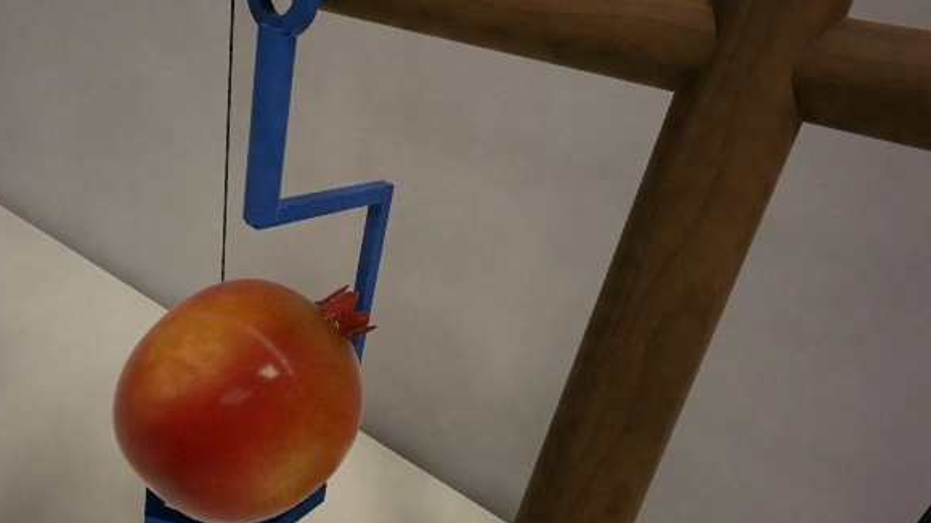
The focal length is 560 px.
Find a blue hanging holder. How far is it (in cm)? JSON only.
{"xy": [267, 190], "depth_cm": 15.6}
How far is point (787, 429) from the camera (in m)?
0.242
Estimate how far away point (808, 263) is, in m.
0.222
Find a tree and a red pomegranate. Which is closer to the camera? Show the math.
Tree: at (673, 246), depth: about 12.0 cm
Red pomegranate: at (188, 401), depth: about 15.3 cm
Comparison: 12.0 < 15.3
Closer to the camera: tree
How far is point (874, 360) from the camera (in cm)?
21.9
